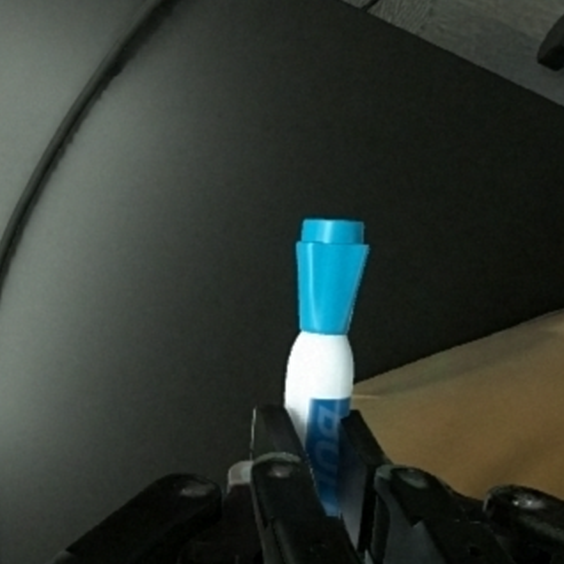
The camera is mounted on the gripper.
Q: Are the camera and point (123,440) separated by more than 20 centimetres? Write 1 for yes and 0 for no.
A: 1
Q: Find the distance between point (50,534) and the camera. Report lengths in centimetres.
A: 44.9 centimetres
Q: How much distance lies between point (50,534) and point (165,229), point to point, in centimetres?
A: 25.6 centimetres
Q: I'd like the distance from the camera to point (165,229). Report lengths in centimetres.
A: 43.9 centimetres
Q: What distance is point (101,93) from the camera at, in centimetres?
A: 43.0 centimetres
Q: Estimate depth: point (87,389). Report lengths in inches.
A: 17.4 inches
